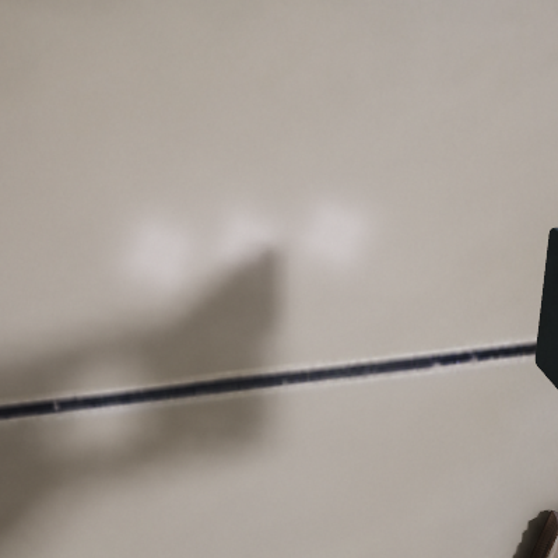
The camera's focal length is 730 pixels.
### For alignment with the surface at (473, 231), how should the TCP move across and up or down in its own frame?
6.0 cm to the right, 1.8 cm down

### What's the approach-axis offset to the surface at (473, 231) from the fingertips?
7.9 cm

